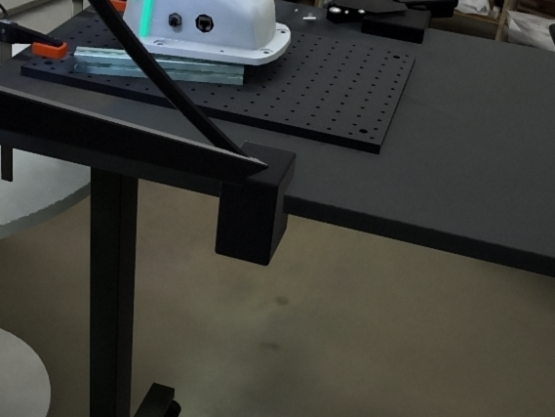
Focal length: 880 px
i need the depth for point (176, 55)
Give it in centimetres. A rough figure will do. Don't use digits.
one hundred eight centimetres
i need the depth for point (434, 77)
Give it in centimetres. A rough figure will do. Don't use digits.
one hundred twenty-three centimetres
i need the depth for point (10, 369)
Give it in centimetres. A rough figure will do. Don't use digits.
two hundred two centimetres
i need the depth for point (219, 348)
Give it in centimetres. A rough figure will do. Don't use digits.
two hundred nineteen centimetres
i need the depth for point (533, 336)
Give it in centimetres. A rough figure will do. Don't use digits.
two hundred thirty-eight centimetres
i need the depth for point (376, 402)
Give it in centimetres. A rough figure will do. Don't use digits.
two hundred nine centimetres
